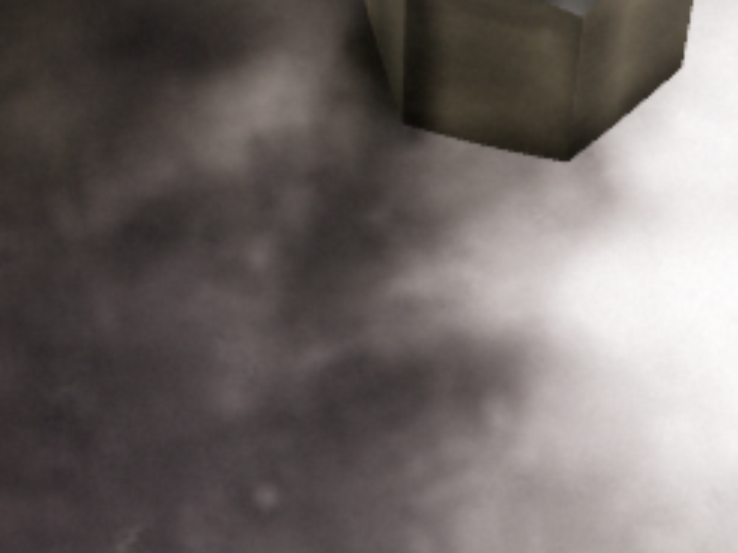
### Depth estimate for pixel 183,515, please. (Unit: m)
Estimated at 0.146 m.

### camera to pixel 706,28 distance pls
(Unit: m)
It's about 0.164 m away.

### Please compute the straight-line distance between pixel 336,464 and pixel 476,345. (Unit: m)
Close to 0.011 m.

### What's the 3D distance pixel 183,515 to pixel 706,28 (m)?
About 0.045 m.

### How far back from the lens is pixel 398,500 (m)?
0.146 m, roughly.

### How far off is pixel 336,464 from whoever took this picture (m)?
Approximately 0.148 m.

